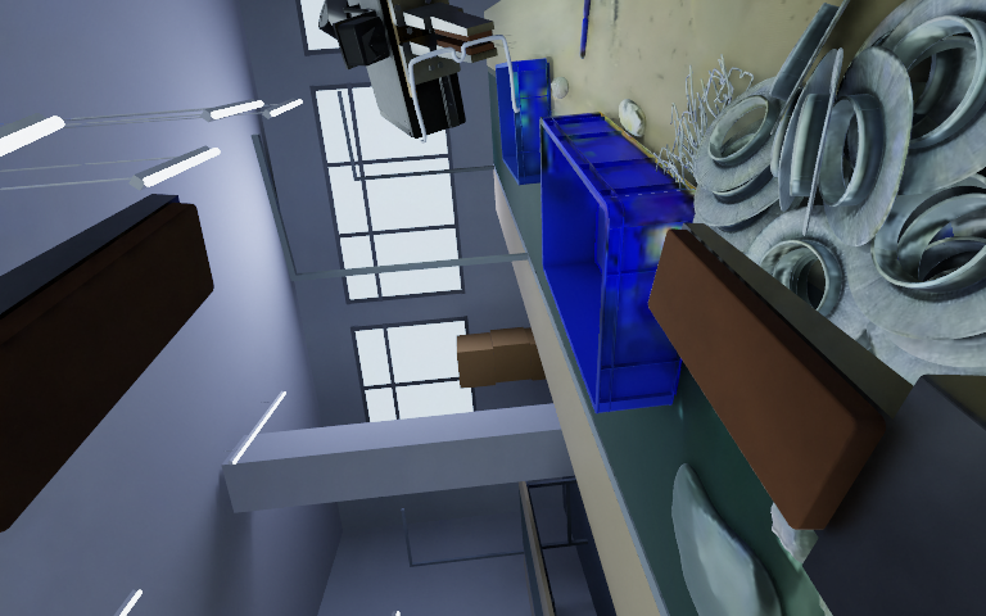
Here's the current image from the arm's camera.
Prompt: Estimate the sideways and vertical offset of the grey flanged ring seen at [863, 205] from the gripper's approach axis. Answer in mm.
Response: Move the gripper 264mm right and 75mm down.

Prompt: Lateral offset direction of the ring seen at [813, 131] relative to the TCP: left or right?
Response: Right, no doubt.

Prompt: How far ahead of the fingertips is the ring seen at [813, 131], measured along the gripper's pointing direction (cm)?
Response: I'd say 25.8cm.

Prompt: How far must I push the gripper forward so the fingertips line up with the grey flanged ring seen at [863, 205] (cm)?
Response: Looks like 22.6cm.

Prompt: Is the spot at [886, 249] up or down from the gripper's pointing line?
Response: Shift down.

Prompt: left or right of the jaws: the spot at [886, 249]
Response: Hmm, right.

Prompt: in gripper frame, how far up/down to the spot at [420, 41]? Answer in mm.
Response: It's 18mm up in the gripper's frame.

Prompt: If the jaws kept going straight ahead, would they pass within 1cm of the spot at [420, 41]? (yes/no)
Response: No

